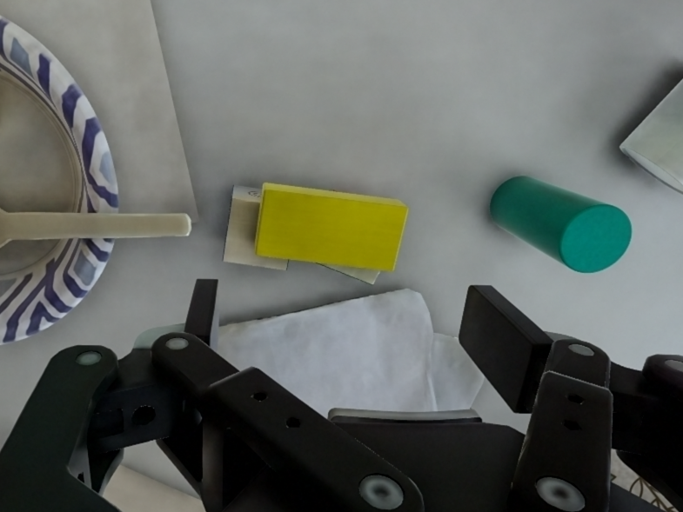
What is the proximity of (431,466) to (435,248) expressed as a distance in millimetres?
188

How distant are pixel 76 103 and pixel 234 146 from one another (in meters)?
0.075

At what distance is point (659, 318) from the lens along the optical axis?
1.011 ft

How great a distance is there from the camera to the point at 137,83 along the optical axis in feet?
0.692

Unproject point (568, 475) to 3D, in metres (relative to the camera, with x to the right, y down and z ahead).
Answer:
(0.033, 0.033, 0.081)

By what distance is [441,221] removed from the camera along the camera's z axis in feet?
0.868

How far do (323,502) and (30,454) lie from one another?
47 millimetres

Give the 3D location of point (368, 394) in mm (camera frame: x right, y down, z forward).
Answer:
(13, 78, 286)

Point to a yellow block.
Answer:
[370,242]

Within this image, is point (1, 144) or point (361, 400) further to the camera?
point (361, 400)

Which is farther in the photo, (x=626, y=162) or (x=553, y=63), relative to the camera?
(x=626, y=162)

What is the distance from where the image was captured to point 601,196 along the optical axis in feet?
0.905

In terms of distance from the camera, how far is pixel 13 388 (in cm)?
25.2

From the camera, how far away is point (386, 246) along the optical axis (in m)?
0.214

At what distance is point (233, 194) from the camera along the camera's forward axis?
0.713 ft

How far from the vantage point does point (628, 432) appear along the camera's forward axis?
127mm

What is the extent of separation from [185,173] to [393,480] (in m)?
0.189

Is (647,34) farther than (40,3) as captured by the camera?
Yes

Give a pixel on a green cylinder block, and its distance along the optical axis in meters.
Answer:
(584, 233), 0.211 meters
